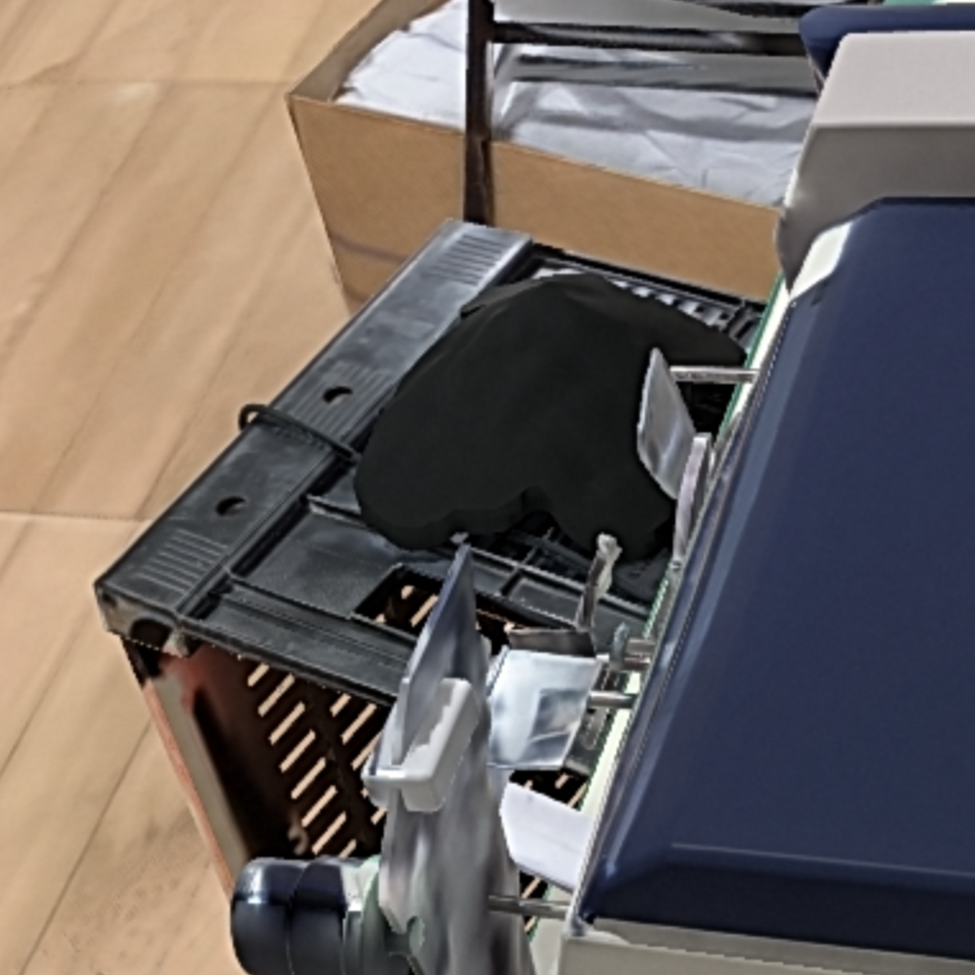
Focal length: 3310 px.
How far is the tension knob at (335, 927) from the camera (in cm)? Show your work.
Real size ≈ 4.0 cm
Edges: (230, 927), (421, 927)
Size in pixels = 421 − 230 = 191 px
Depth = focal length × real size ÷ size in pixels = 3310 × 4.0 ÷ 191 = 69.3 cm
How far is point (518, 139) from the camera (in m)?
2.267
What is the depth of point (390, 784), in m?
0.692
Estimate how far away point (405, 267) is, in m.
1.655
